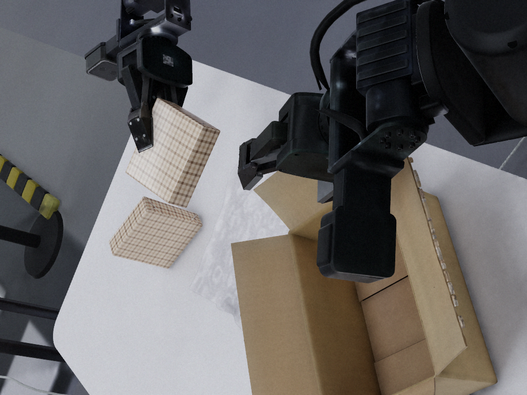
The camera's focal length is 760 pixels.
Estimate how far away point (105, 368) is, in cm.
129.4
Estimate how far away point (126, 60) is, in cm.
94.2
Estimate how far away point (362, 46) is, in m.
0.513
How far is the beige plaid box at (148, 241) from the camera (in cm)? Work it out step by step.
True span ≈ 10.7 cm
Opposite edges: (134, 260), (176, 206)
Span in the image = √((176 − 134)² + (260 − 206)²) = 68 px
Depth = focal length × true span / span in the image = 760 × 10.7 / 68 = 119.6 cm
